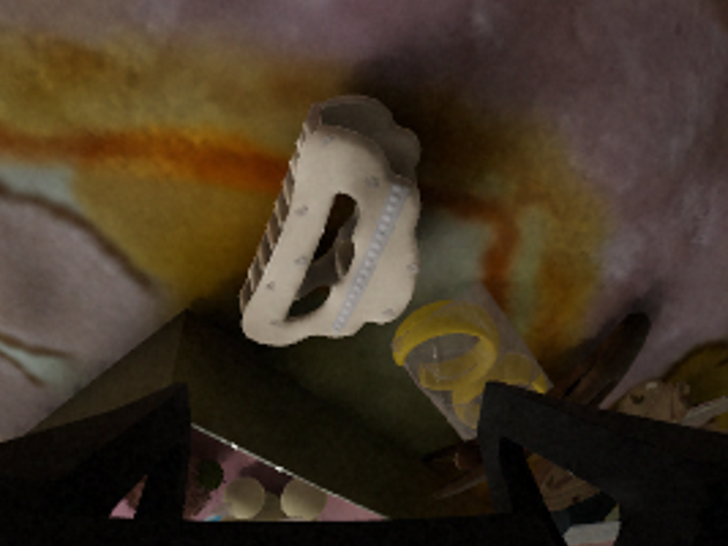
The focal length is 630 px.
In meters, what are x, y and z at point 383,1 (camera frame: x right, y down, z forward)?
(0.006, -0.063, 0.139)

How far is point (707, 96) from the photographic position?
17.0 centimetres

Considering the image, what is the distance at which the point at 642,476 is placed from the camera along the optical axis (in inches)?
3.05

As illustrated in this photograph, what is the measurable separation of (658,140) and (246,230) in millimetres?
126

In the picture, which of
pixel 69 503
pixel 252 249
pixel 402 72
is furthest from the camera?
pixel 252 249

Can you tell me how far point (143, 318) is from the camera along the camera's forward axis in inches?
7.89

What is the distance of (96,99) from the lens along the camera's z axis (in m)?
0.148

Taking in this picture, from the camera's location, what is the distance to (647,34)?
154 millimetres

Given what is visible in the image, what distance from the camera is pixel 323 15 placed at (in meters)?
0.142

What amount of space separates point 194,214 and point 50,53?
0.062m

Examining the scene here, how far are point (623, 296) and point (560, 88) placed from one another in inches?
3.43

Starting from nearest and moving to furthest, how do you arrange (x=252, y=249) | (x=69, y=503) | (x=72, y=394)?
1. (x=69, y=503)
2. (x=252, y=249)
3. (x=72, y=394)

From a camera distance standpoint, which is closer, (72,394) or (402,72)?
(402,72)

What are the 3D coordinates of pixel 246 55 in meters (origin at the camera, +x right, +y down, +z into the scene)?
(-0.028, -0.053, 0.148)

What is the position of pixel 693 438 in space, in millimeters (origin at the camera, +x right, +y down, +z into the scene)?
(47, 22, 79)

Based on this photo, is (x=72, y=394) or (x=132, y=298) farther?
(x=72, y=394)

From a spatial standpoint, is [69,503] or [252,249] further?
[252,249]

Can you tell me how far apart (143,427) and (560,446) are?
0.224ft

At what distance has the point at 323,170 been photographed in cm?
14.0

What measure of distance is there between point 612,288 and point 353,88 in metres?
0.118

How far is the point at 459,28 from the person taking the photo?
0.480 feet

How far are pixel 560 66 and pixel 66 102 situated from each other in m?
0.130

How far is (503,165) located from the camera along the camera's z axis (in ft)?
0.581
